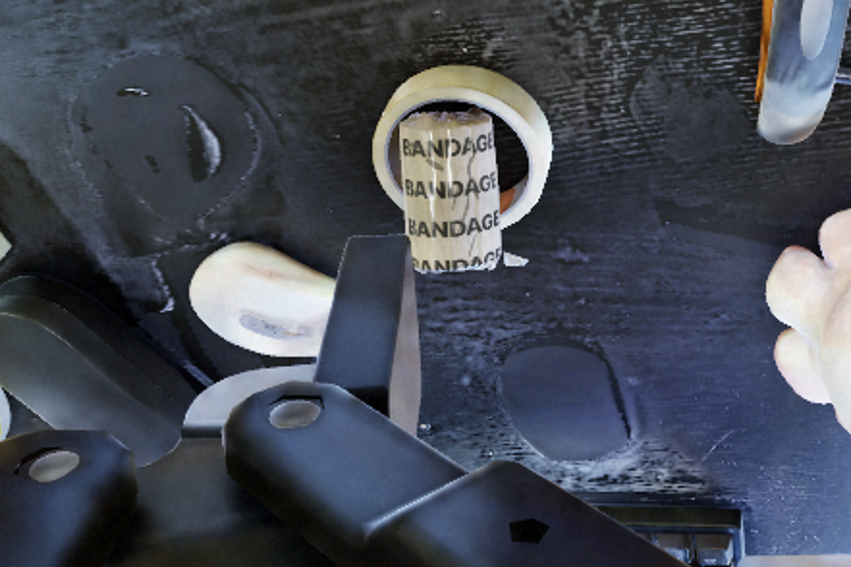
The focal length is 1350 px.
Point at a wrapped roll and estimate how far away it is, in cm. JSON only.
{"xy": [467, 213], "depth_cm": 69.0}
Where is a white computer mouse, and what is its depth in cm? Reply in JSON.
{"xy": [288, 324], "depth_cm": 78.8}
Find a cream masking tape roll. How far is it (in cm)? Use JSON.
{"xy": [444, 78], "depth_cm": 70.5}
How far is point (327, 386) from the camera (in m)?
0.12
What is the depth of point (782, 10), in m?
0.59
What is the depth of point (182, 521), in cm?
10.9
